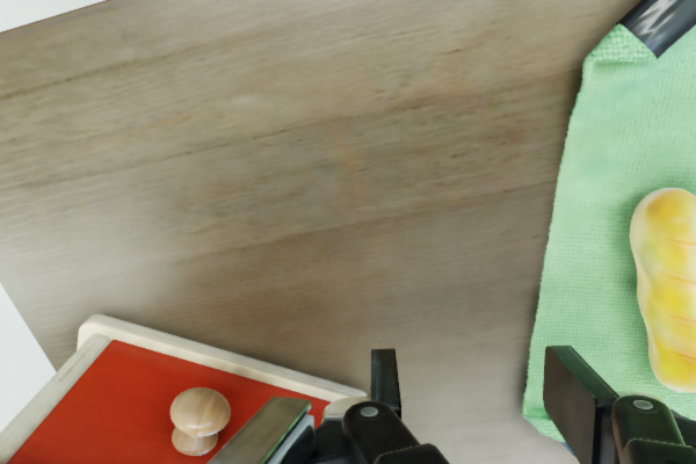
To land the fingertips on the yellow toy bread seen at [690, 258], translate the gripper 93 mm to the right, 27 mm up and 42 mm forward.
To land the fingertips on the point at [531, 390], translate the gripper 49 mm to the right, 49 mm down and 82 mm forward.
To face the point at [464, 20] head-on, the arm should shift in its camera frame up.
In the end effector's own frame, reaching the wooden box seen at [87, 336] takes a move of 167 mm to the left, 21 mm down and 82 mm forward.
